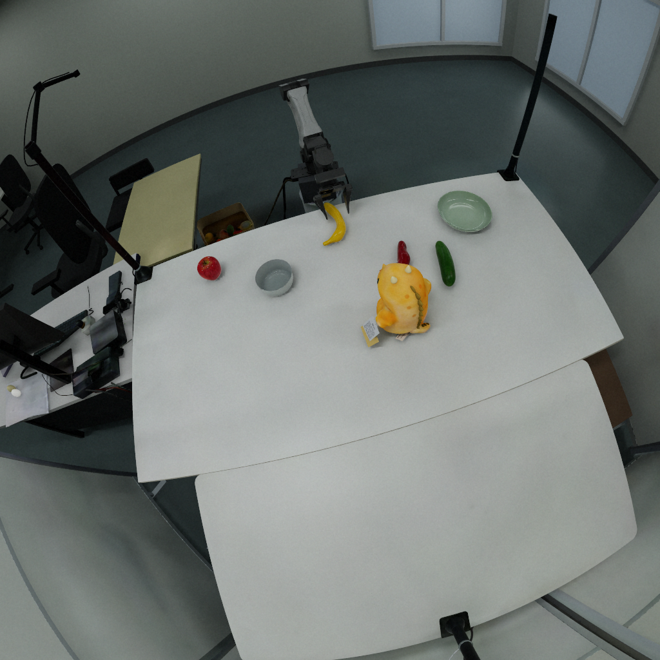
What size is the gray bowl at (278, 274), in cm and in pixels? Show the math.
Physical span: about 11.8 cm
Edge pixels: (262, 290), (288, 263)
Span in the image = sqrt((288 - 262)^2 + (290 - 263)^2) = 37 px
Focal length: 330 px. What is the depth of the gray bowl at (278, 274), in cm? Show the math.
Depth = focal length * physical span / span in the image = 330 * 11.8 / 37 = 105.2 cm
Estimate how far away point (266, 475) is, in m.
0.802
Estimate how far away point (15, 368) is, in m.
1.151
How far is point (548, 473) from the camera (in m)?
0.689
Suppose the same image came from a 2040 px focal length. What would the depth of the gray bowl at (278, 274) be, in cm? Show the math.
Depth = focal length * physical span / span in the image = 2040 * 11.8 / 37 = 650.6 cm
